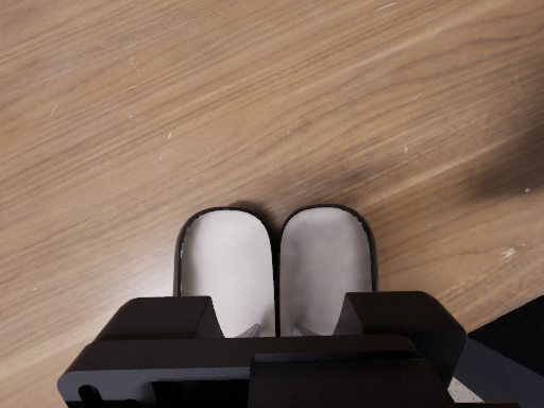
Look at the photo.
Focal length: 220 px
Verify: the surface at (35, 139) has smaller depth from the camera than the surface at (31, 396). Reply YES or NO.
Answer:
NO.
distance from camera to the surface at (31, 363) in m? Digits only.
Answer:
0.154
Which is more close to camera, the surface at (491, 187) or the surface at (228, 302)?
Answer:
surface at (228, 302)
